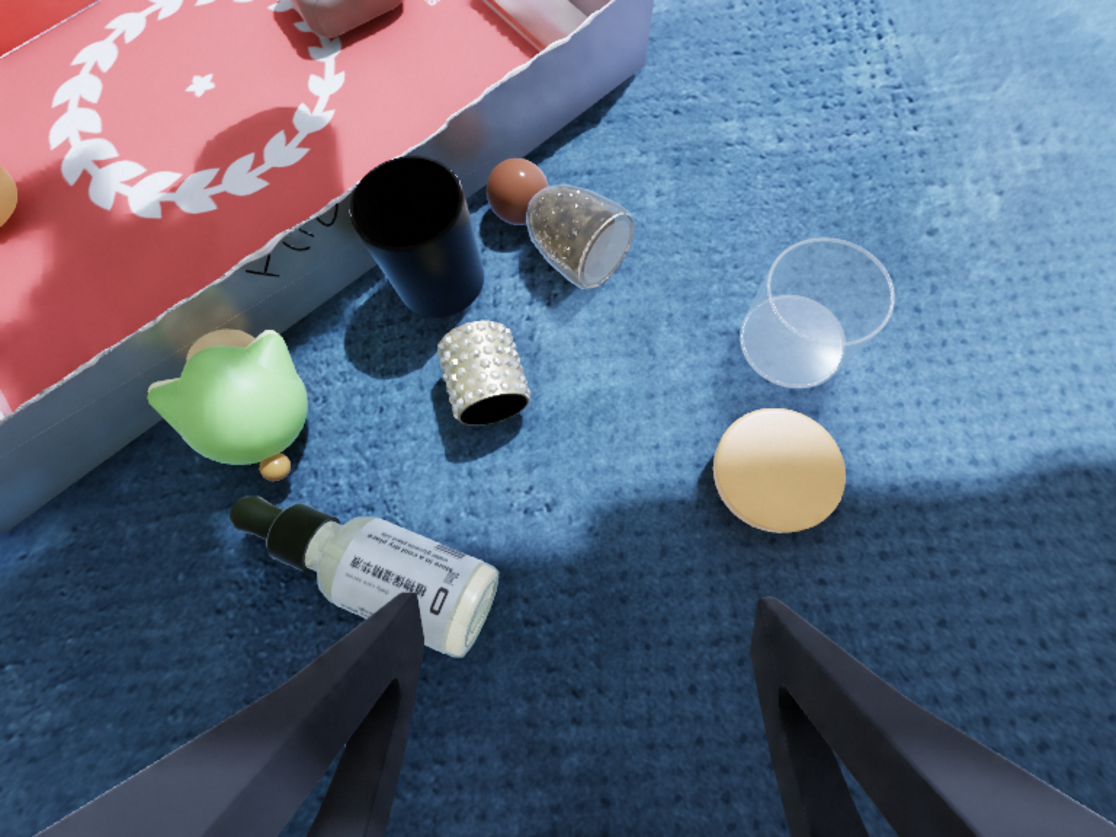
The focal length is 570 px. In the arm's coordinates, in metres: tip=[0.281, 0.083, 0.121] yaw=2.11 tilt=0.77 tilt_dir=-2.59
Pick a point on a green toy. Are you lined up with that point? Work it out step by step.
Green toy: at (230, 381)
Where the gripper would land if it went straight down: (587, 616)
Offset right in the image ≈ -0.106 m
Offset up in the image ≈ 0.066 m
Image right, in the arm's axes = (cos(yaw), sin(yaw)) = (cos(2.11), sin(2.11)) = (-0.513, 0.858)
Image up, in the arm's axes = (-sin(yaw), cos(yaw)) = (-0.858, -0.513)
Move = offset right × image right + offset up × image up = -0.106 × (-0.513, 0.858) + 0.066 × (-0.858, -0.513) = (-0.002, -0.125) m
Target = tip + move = (0.281, 0.083) + (-0.002, -0.125) = (0.279, -0.042) m
Length of the move = √((-0.002)² + (-0.125)²) = 0.125 m
Lined up (within 0.02 m)? 0.125 ≥ 0.02, so no
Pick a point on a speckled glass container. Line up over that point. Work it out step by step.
Speckled glass container: at (586, 241)
Where the gripper would land if it went straight down: (587, 616)
Offset right in the image ≈ 0.000 m
Offset up in the image ≈ 0.117 m
Image right, in the arm's axes = (cos(yaw), sin(yaw)) = (cos(2.11), sin(2.11)) = (-0.513, 0.858)
Image up, in the arm's axes = (-sin(yaw), cos(yaw)) = (-0.858, -0.513)
Move = offset right × image right + offset up × image up = 0.000 × (-0.513, 0.858) + 0.117 × (-0.858, -0.513) = (-0.100, -0.060) m
Target = tip + move = (0.281, 0.083) + (-0.100, -0.060) = (0.181, 0.023) m
Length of the move = √((-0.100)² + (-0.060)²) = 0.117 m
Lined up before moving (within 0.02 m)? 0.117 ≥ 0.02, so no
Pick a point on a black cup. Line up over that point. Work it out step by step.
Black cup: at (427, 211)
Where the gripper would land if it went straight down: (587, 616)
Offset right in the image ≈ -0.056 m
Offset up in the image ≈ 0.137 m
Image right, in the arm's axes = (cos(yaw), sin(yaw)) = (cos(2.11), sin(2.11)) = (-0.513, 0.858)
Image up, in the arm's axes = (-sin(yaw), cos(yaw)) = (-0.858, -0.513)
Move = offset right × image right + offset up × image up = -0.056 × (-0.513, 0.858) + 0.137 × (-0.858, -0.513) = (-0.089, -0.118) m
Target = tip + move = (0.281, 0.083) + (-0.089, -0.118) = (0.192, -0.035) m
Length of the move = √((-0.089)² + (-0.118)²) = 0.148 m
Lined up before moving (within 0.02 m)? 0.148 ≥ 0.02, so no
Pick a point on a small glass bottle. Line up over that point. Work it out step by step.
Small glass bottle: at (374, 558)
Where the gripper would land if it went straight down: (587, 616)
Offset right in the image ≈ -0.060 m
Offset up in the image ≈ 0.015 m
Image right, in the arm's axes = (cos(yaw), sin(yaw)) = (cos(2.11), sin(2.11)) = (-0.513, 0.858)
Image up, in the arm's axes = (-sin(yaw), cos(yaw)) = (-0.858, -0.513)
Move = offset right × image right + offset up × image up = -0.060 × (-0.513, 0.858) + 0.015 × (-0.858, -0.513) = (0.018, -0.059) m
Target = tip + move = (0.281, 0.083) + (0.018, -0.059) = (0.299, 0.024) m
Length of the move = √(0.018² + (-0.059)²) = 0.062 m
Lined up before moving (within 0.02 m)? 0.062 ≥ 0.02, so no
